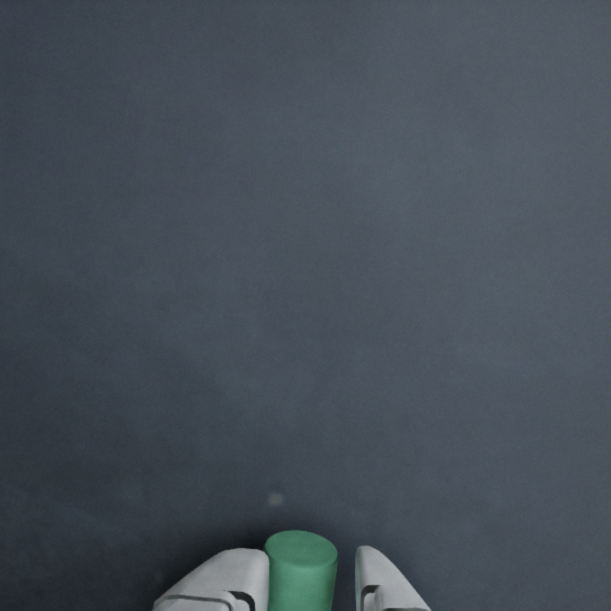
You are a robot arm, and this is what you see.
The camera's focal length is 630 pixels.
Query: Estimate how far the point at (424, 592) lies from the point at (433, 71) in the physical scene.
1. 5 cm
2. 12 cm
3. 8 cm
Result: 3. 8 cm
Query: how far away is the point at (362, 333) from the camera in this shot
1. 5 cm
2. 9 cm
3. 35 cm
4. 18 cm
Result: 2. 9 cm
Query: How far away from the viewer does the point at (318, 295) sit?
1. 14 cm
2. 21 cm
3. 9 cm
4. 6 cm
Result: 3. 9 cm
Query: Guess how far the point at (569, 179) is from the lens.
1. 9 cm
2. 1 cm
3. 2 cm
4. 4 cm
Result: 1. 9 cm
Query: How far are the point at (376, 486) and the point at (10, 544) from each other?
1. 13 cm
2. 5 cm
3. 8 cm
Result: 2. 5 cm
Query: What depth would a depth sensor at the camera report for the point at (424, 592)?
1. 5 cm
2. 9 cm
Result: 2. 9 cm
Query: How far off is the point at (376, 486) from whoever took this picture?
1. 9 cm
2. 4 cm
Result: 1. 9 cm
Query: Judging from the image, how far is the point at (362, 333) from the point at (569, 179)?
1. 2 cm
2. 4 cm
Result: 2. 4 cm
